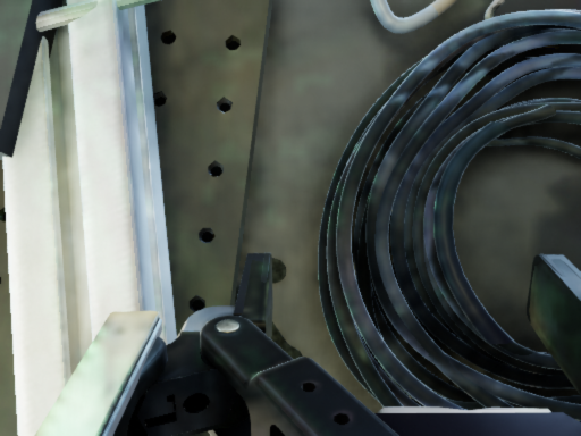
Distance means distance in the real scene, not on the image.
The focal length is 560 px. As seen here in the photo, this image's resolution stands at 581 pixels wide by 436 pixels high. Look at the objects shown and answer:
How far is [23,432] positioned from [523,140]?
0.198 meters

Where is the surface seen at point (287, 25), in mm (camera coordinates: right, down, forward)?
(-1, -80, 232)

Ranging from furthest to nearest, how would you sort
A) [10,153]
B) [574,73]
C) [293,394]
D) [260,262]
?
[574,73], [10,153], [260,262], [293,394]

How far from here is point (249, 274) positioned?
5.71 inches

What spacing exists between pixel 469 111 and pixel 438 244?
0.055m

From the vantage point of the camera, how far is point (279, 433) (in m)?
0.095

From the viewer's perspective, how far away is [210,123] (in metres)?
0.213

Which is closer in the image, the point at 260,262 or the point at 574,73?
the point at 260,262

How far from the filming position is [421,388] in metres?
0.162

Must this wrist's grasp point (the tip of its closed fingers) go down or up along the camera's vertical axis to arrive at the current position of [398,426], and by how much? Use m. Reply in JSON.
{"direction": "down", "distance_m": 0.019}

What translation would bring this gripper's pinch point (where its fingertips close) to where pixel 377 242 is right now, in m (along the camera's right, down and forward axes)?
(-0.003, -0.007, 0.018)

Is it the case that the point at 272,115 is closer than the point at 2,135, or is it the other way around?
the point at 2,135

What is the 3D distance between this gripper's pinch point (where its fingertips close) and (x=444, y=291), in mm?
26

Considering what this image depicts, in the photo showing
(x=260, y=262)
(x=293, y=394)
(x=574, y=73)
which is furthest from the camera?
(x=574, y=73)

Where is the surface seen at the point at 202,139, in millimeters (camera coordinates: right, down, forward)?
(-33, -30, 212)

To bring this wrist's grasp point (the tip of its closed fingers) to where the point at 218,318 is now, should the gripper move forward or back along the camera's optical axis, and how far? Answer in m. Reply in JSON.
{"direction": "back", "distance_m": 0.051}

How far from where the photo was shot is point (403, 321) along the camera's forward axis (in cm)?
18.3

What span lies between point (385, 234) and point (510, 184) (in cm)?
6.5

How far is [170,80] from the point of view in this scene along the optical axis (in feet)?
0.710

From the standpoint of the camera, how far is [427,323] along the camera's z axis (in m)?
0.192

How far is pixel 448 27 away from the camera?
9.06 inches

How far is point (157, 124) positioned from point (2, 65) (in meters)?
0.059

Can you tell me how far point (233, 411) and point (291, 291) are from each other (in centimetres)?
9.9

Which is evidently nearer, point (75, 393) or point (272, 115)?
point (75, 393)

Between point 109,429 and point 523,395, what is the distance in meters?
0.137

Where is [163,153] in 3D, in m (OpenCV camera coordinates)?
(-0.048, -0.024, 0.212)

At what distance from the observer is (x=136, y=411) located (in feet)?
0.360
